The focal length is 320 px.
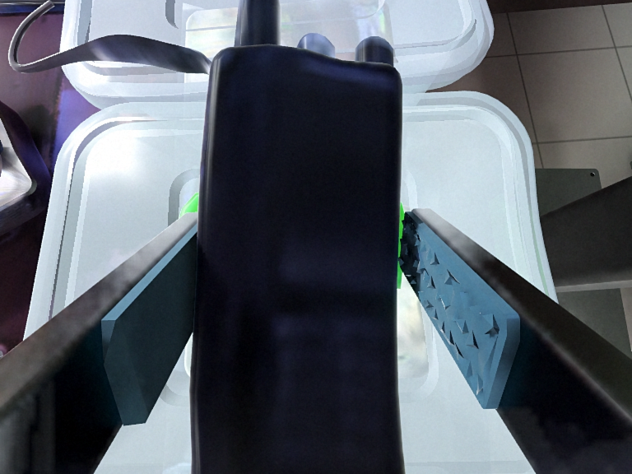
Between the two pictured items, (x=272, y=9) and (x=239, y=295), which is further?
(x=272, y=9)

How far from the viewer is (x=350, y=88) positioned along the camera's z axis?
0.08 metres

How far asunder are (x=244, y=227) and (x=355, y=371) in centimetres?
4.1

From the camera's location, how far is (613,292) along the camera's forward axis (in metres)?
0.84

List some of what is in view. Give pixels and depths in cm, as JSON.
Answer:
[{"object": "black walkie talkie", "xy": [257, 300], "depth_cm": 7.0}]

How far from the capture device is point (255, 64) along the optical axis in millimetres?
82

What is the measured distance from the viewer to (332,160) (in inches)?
3.10

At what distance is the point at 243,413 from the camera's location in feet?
0.22

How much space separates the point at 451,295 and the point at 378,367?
2.4 cm

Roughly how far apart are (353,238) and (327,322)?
0.02 meters

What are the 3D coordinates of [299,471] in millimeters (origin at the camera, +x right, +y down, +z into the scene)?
(-4, 49, 68)

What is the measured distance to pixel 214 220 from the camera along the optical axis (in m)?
0.07

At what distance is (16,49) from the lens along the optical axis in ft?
0.48

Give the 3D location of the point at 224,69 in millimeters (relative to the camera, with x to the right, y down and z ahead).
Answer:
(-23, -43, 82)

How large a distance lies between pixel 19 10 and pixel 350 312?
496 mm

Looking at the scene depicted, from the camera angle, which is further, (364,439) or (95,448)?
(364,439)

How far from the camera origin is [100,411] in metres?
0.05

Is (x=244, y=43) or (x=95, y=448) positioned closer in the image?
(x=95, y=448)
